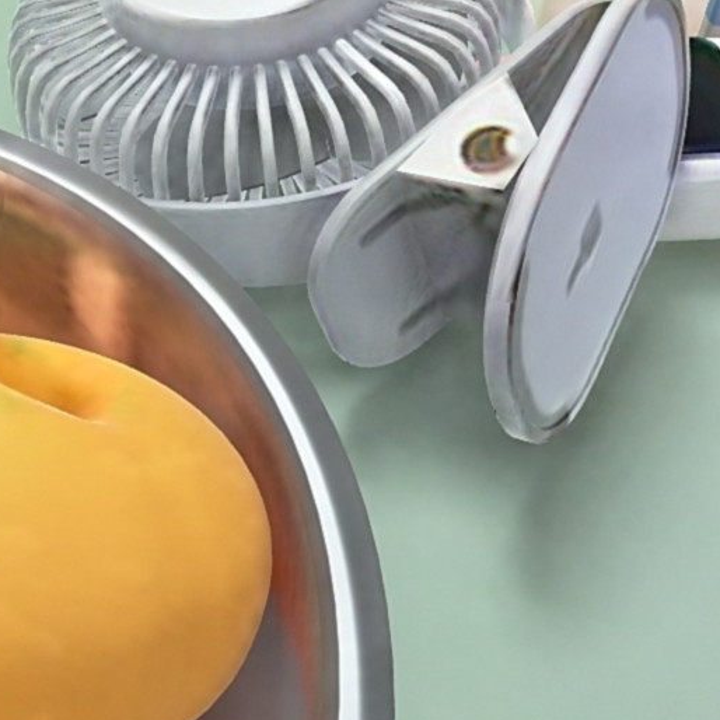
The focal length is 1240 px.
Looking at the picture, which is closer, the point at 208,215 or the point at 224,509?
the point at 224,509

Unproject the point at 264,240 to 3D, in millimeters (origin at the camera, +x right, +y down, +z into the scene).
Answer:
(-25, -31, 315)

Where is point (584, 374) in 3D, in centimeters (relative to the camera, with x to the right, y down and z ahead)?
(5.7, 0.4, 31.8)

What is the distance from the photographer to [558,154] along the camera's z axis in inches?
10.33

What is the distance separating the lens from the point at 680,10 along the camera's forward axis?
0.314 m

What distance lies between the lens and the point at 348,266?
0.295 meters

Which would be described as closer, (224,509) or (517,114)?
(224,509)

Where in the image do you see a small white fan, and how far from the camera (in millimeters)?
[261, 58], 319 millimeters

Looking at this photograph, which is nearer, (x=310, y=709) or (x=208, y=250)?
(x=310, y=709)

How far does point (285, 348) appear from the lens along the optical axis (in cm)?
22.1

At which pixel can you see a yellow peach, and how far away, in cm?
[136, 584], 16.5 cm

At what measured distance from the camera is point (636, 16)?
28.5 cm

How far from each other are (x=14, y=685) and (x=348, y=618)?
0.051m

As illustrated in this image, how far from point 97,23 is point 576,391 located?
0.163 meters

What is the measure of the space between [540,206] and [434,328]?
8.2 cm

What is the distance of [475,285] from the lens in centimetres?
30.9

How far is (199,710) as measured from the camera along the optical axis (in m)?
0.184

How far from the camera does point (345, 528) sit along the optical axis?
0.197 metres

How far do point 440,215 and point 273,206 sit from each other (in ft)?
0.142
